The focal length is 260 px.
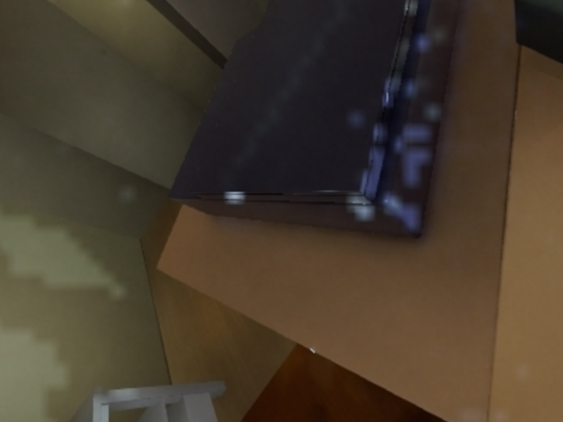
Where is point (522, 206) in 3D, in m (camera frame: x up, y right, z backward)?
(0.004, 0.196, -0.198)

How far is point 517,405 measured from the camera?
16.5cm

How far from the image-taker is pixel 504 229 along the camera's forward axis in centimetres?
20.5

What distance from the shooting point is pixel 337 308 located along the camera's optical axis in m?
0.279

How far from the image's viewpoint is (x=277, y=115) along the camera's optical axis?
287mm

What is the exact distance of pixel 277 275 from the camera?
13.94 inches

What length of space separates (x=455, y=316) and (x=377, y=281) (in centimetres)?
7.1

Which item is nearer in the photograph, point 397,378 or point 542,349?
point 542,349

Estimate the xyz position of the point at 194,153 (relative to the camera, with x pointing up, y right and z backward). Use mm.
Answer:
(102, -146, -468)

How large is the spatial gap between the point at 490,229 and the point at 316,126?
0.173m

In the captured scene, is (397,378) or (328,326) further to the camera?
(328,326)

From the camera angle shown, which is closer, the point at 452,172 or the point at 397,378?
the point at 397,378

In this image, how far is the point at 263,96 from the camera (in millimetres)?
325

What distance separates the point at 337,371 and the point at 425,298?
0.916 m

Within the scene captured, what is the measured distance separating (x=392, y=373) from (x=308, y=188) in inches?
6.90

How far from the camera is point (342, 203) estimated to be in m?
0.216

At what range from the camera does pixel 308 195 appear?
22.1 cm
